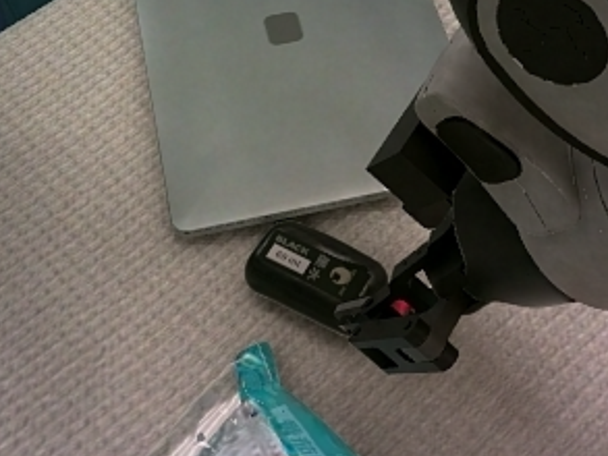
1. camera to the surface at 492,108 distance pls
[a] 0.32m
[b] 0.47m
[a] 0.32m
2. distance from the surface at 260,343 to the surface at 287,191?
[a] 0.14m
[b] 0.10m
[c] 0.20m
[b] 0.10m
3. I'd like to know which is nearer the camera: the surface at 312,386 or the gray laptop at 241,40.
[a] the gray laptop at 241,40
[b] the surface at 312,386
[b] the surface at 312,386
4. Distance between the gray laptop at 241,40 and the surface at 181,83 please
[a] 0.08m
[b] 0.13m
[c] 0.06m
[c] 0.06m
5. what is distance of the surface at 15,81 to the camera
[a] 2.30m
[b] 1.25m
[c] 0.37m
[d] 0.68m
[d] 0.68m
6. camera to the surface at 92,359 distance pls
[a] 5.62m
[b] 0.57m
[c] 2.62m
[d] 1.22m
[b] 0.57m
